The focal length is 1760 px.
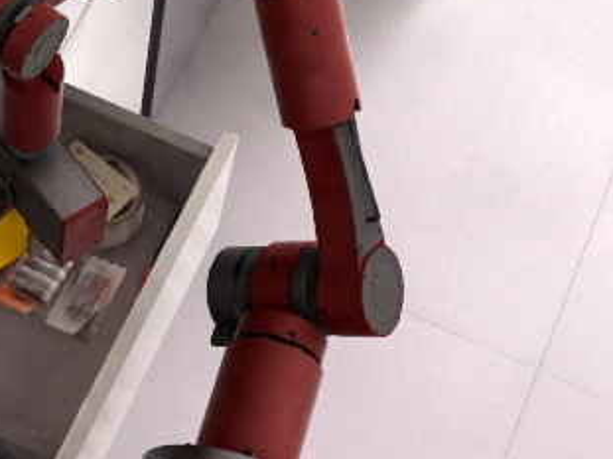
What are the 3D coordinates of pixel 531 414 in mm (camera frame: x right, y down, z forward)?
(347, 286, 2727)

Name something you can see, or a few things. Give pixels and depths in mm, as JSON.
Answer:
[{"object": "drawer", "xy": [22, 367], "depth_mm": 1753}]

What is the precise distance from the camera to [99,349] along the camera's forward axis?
69.80 inches

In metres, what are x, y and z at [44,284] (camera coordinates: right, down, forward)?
(-0.266, 0.056, 1.777)

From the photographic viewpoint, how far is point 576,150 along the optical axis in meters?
2.952

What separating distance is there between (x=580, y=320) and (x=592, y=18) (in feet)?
1.900

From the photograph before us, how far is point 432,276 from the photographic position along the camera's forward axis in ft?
9.213

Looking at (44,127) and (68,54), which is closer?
(44,127)

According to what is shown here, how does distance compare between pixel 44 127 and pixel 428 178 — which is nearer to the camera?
pixel 44 127

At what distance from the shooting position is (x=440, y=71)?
298.2 centimetres

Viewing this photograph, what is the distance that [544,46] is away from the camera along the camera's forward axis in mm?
3036

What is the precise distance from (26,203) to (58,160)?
51mm

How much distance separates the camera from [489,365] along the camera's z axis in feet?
9.035

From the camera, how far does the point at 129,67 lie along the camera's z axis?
248.0 cm

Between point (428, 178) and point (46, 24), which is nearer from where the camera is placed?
point (46, 24)

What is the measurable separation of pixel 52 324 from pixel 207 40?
124.2 centimetres

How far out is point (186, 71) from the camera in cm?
291.0

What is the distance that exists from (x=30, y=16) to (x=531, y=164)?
1774mm
